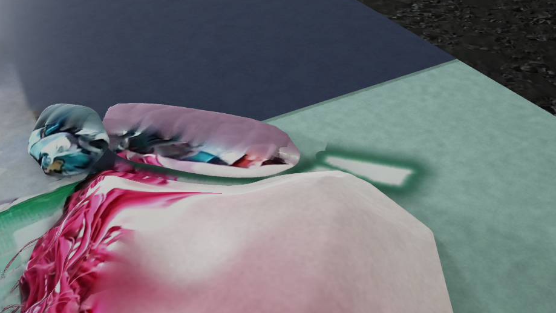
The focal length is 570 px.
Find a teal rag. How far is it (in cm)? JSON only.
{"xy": [81, 143], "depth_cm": 50.3}
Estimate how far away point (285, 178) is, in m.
0.480
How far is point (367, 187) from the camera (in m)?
0.469
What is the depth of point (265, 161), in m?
0.493
